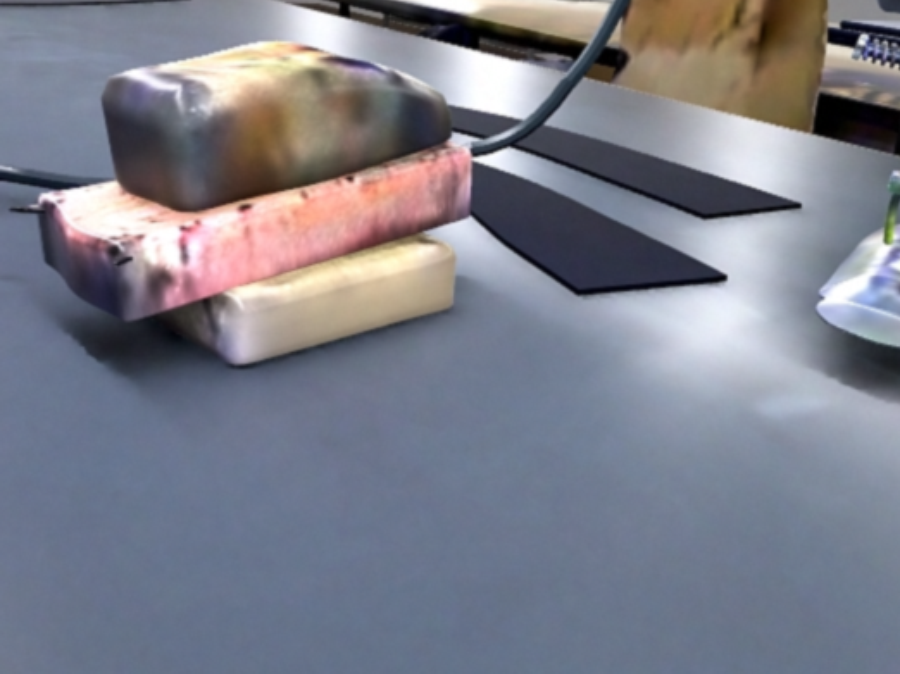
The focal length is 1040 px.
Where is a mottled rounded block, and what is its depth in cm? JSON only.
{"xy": [290, 111], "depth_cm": 33.5}
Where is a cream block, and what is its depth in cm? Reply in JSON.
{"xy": [314, 309], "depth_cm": 34.5}
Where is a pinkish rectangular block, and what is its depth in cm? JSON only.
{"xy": [126, 252], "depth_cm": 29.9}
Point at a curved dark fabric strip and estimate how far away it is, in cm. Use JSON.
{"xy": [725, 202], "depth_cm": 59.2}
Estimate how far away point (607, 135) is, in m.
0.766
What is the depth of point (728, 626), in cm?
23.2
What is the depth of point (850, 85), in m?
1.883
